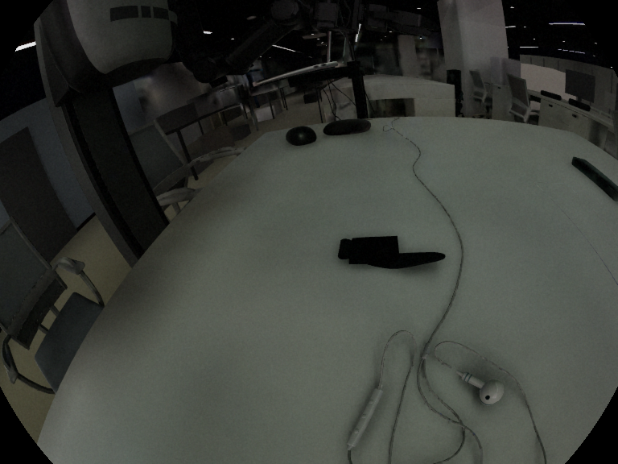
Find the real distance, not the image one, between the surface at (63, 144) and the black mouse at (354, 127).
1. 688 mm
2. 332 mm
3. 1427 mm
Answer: 1
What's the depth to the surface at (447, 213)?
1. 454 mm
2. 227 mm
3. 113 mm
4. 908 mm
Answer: 2
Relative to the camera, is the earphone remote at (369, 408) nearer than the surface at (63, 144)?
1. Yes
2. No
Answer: 1
